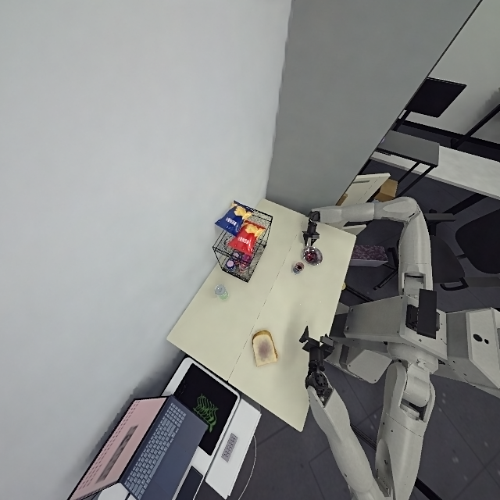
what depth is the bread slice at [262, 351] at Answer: ~84.3 centimeters
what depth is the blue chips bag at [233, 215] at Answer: ~81.4 centimeters
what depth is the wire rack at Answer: ~105.7 centimeters
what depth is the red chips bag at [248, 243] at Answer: ~77.8 centimeters
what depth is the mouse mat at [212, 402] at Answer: ~90.9 centimeters
